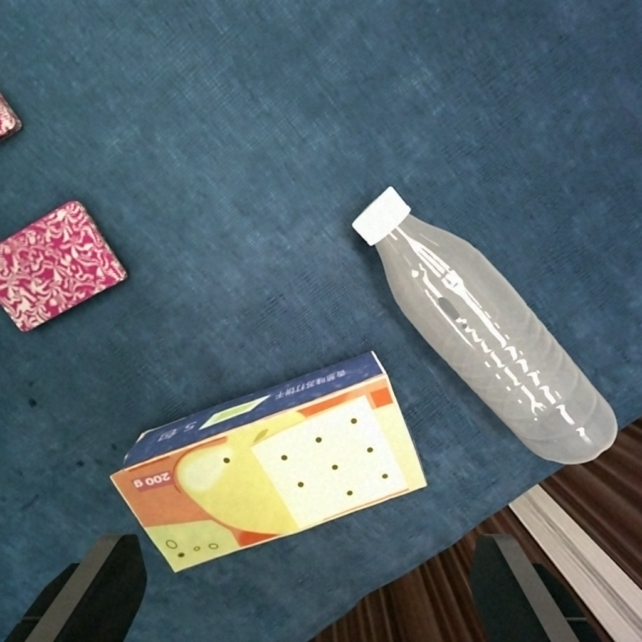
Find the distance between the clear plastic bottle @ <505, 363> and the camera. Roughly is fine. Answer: The distance between the lens and the clear plastic bottle @ <505, 363> is 0.19 m.
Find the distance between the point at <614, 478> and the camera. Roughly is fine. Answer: The distance between the lens and the point at <614, 478> is 0.39 m.
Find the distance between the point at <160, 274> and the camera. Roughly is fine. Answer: The distance between the lens and the point at <160, 274> is 0.23 m.
